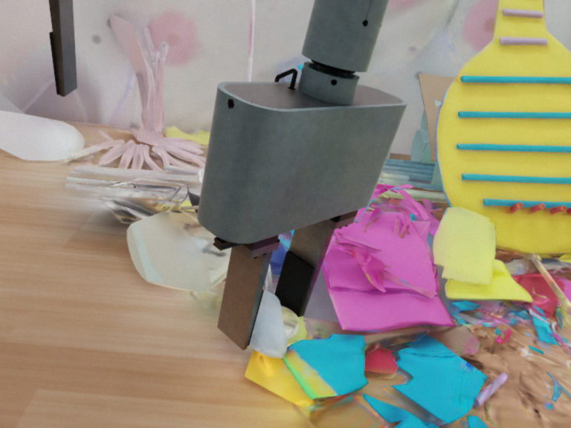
Input: Let me check the distance from the pale yellow slab near column 468, row 262 to the blue scrap near column 428, row 369.
1) 2.7 in
2) 4.8 in
Output: 2
Input: What's the depth to the blue scrap near column 428, row 369?
1) 27.2 in
2) 15.1 in
Output: 2
Input: distance camera the blue offcut near column 324, row 360
1) 24.3 in
2) 8.7 in
3) 5.2 in
4) 14.5 in
Output: 4
Input: For my depth test, please say which of the round translucent disc near column 290, row 321 and the pale yellow slab near column 468, row 262 is the farther object.
1) the pale yellow slab
2) the round translucent disc
Output: 1
Input: Range to the pink fringe near column 369, row 268?
1) 16.9 in
2) 11.7 in
Output: 1
Input: Work out how far the pink fringe near column 369, row 268 is from the pale pink fringed craft near column 154, row 111.
1) 3.5 in
2) 9.6 in
3) 16.0 in
4) 5.8 in
Output: 3
